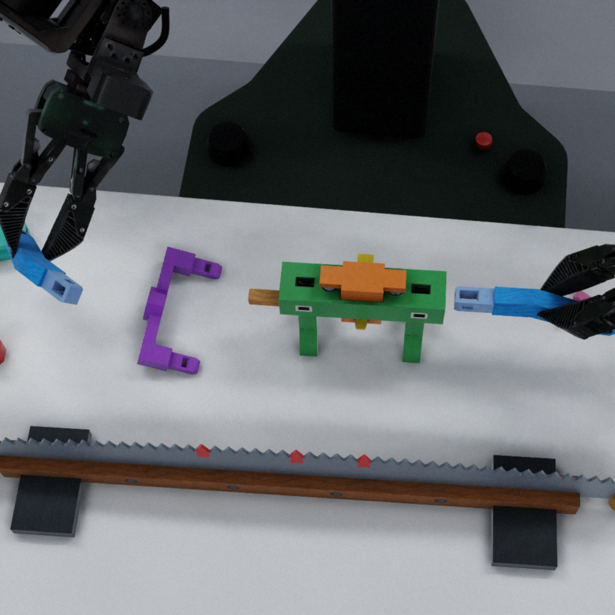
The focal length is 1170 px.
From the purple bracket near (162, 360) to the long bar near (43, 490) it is 6.8 in.
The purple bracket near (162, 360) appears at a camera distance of 46.7 in.
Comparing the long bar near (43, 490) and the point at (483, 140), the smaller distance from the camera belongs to the long bar near (43, 490).
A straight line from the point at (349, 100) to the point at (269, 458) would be 34.1 in long.
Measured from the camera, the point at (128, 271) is 49.5 in away.
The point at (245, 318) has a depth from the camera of 48.4 in.
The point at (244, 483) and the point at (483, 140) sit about 35.9 in from each other.
